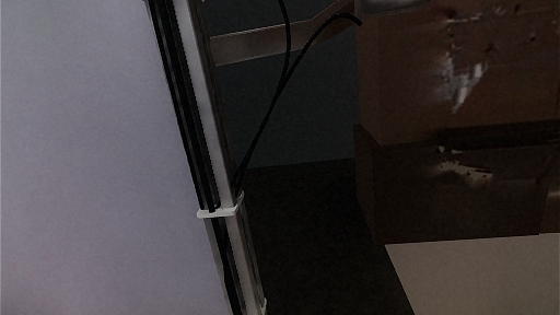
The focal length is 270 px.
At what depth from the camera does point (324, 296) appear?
1251 millimetres

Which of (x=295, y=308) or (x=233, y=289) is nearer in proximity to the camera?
(x=233, y=289)

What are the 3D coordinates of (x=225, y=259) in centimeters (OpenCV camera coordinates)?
(-4.7, 8.8, 23.1)

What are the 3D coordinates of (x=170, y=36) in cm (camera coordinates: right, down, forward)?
(-7.2, -7.9, 17.4)

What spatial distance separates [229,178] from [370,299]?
1253 millimetres

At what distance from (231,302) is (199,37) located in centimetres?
22.8

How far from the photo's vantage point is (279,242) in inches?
66.48

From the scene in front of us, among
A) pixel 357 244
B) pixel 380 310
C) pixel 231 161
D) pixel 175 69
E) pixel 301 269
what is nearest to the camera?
pixel 175 69

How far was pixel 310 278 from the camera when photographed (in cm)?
137.1

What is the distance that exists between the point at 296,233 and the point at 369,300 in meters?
0.64

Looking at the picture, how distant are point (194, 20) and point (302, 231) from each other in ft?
5.58

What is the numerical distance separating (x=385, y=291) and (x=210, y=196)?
1295 millimetres

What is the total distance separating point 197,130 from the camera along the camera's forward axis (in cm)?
20.9

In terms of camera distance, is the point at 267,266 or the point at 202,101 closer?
the point at 202,101

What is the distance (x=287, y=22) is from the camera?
18.8cm

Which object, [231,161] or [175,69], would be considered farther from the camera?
[231,161]

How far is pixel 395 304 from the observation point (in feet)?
3.81

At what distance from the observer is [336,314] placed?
3.796 feet

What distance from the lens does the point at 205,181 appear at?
0.21m

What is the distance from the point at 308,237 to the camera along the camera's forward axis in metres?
1.69

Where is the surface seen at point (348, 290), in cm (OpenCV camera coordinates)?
(32.4, 63.1, 126.7)

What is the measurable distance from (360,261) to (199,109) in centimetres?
145.5

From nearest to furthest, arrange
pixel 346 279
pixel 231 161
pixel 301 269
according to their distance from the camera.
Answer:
pixel 231 161
pixel 346 279
pixel 301 269
